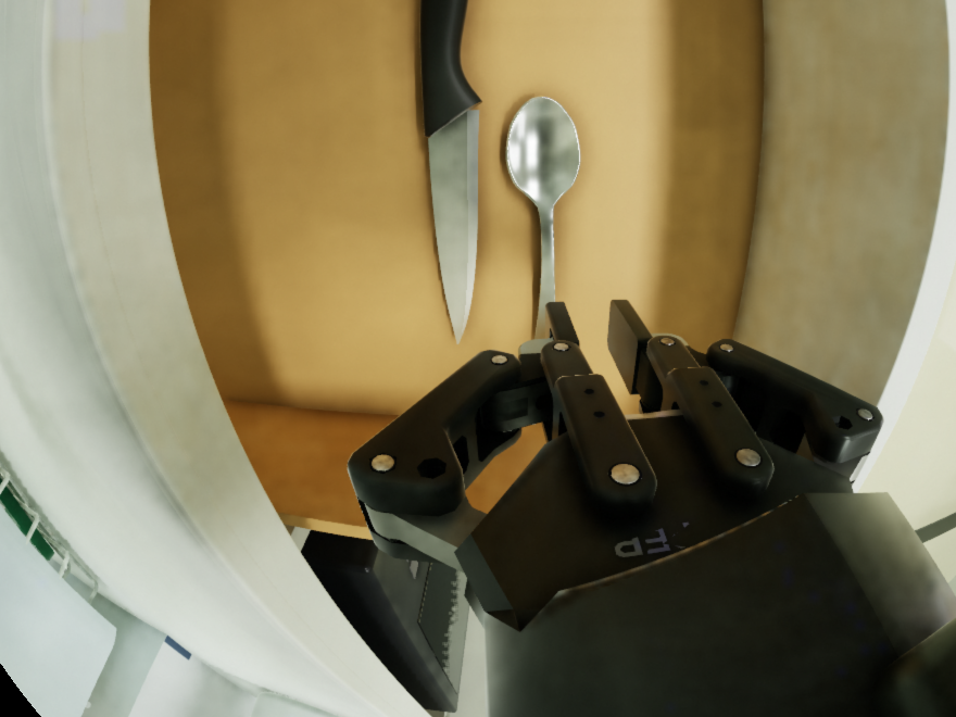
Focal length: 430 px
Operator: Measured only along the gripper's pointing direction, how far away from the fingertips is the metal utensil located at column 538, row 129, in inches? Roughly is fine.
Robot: 2 in.
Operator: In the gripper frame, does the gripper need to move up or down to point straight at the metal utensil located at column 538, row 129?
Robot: Up.
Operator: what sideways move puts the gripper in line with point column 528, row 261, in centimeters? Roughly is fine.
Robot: 2 cm to the left.
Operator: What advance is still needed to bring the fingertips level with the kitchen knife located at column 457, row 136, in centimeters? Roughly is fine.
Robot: 6 cm.
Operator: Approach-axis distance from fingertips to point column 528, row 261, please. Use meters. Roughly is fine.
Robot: 0.07 m.
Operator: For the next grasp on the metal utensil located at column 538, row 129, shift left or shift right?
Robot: Left.
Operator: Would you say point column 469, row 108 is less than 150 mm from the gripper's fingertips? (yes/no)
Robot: Yes.
